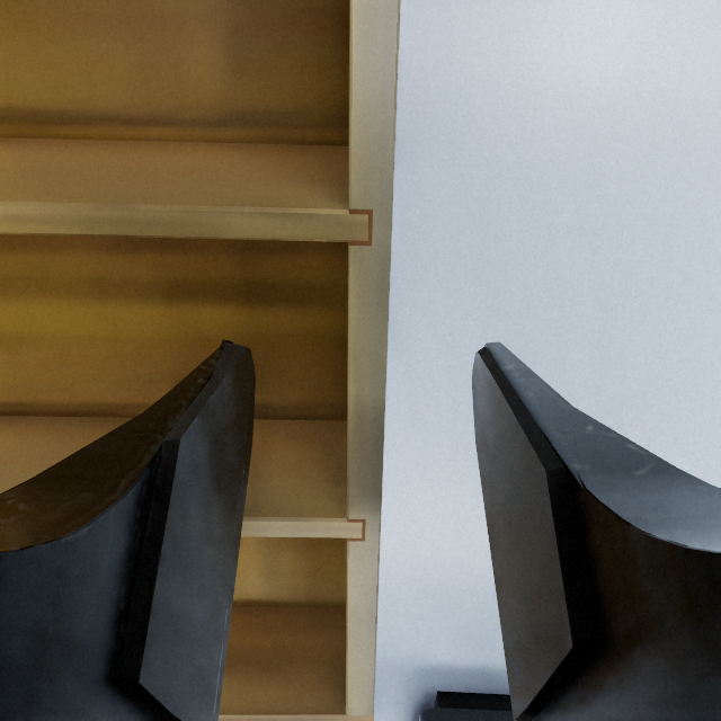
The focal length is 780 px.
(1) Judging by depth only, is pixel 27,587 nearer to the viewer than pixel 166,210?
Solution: yes
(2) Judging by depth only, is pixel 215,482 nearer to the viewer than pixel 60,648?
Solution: no
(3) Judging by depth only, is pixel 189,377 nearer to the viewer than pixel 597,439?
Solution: no
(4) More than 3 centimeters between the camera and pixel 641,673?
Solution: yes
